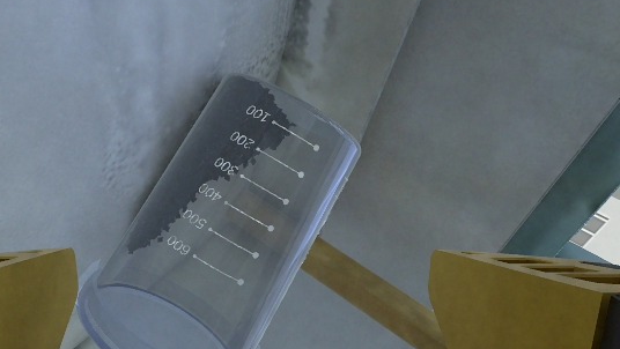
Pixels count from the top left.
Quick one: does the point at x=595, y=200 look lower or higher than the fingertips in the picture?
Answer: Higher.
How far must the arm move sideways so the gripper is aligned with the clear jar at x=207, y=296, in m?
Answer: 0.019 m left.
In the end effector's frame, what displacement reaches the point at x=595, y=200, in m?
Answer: 0.234 m right / 0.043 m down / 0.175 m forward.
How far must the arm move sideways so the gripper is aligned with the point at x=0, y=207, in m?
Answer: 0.093 m left.
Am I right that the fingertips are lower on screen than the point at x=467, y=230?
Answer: Yes.
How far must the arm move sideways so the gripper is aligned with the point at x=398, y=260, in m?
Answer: 0.125 m right.
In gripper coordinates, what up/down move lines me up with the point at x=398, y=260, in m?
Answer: 0.120 m down.
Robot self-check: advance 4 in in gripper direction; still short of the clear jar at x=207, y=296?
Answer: No.
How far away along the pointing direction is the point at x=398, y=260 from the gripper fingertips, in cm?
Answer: Roughly 23.5 cm.
